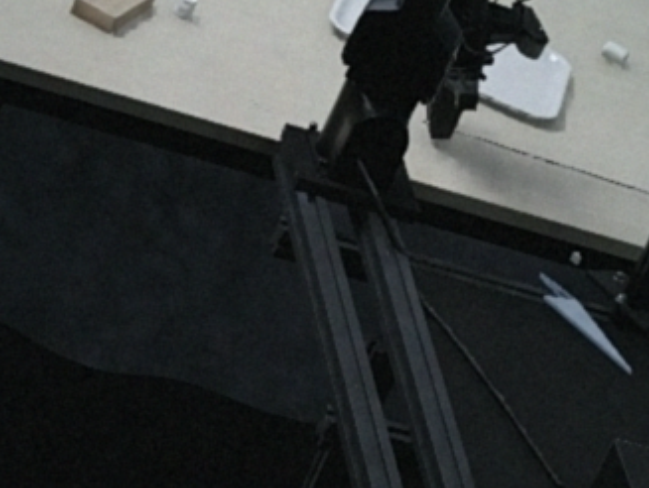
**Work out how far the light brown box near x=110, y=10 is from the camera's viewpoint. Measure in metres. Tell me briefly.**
About 3.92 meters.

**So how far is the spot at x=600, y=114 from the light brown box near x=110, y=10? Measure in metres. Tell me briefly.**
Around 0.60 meters, point to point.

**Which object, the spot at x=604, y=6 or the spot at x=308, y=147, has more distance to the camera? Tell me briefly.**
The spot at x=604, y=6, I'd say.

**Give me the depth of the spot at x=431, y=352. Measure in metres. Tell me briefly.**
3.57 meters from the camera.

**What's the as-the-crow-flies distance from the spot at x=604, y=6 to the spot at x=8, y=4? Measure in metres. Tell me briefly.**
Roughly 0.88 meters in a straight line.

